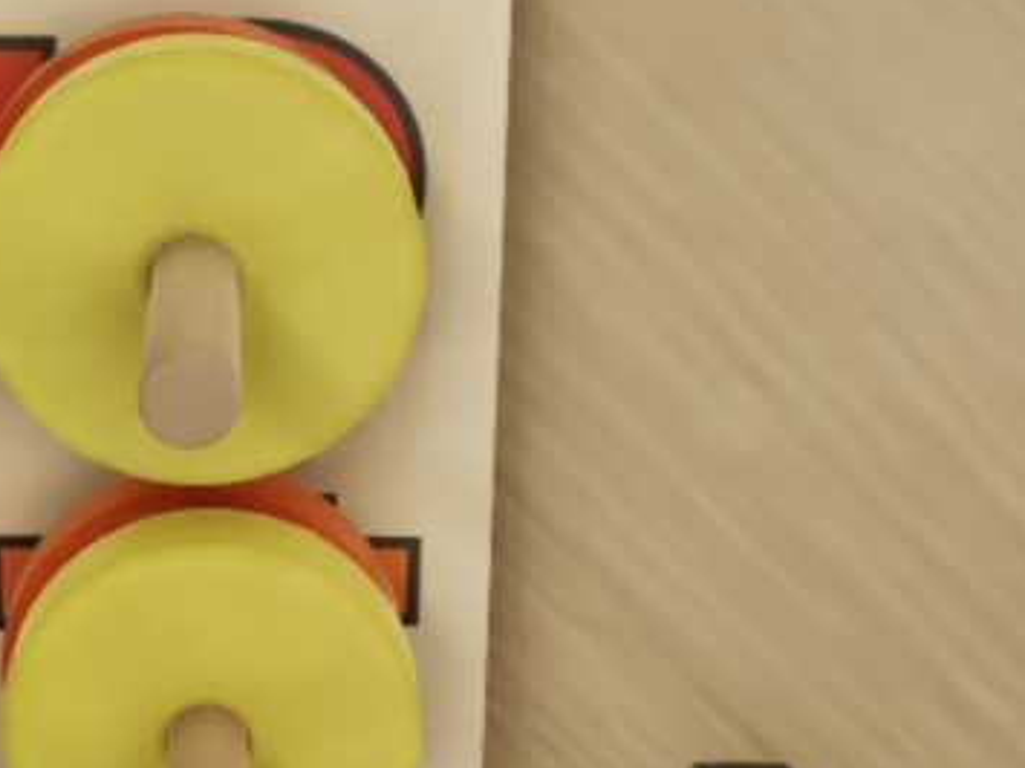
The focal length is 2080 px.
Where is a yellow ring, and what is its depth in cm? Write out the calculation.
Position in the image: (174, 636)
Edge pixels: (0, 713), (420, 713)
Apparent size = 420 - 0 = 420 px
True size ~ 3.6 cm
Depth = focal length * true size / apparent size = 2080 * 3.6 / 420 = 17.8 cm
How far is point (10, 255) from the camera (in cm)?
16.6
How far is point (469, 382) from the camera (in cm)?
19.2
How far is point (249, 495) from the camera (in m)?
0.186
